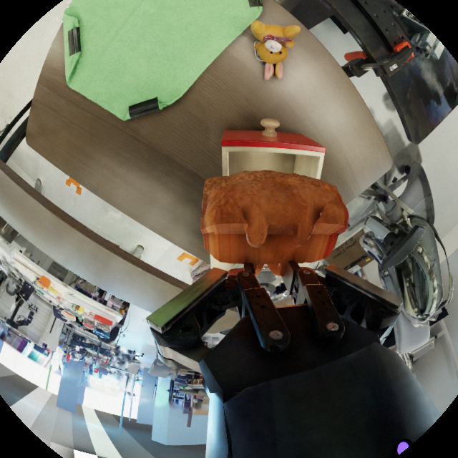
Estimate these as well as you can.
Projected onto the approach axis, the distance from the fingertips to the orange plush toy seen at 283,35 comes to 5 cm.
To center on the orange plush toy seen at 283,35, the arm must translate right.
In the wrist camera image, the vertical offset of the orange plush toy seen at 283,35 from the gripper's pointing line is 25 cm up.
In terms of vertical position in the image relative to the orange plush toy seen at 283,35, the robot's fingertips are further down.
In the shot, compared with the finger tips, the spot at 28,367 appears lower.
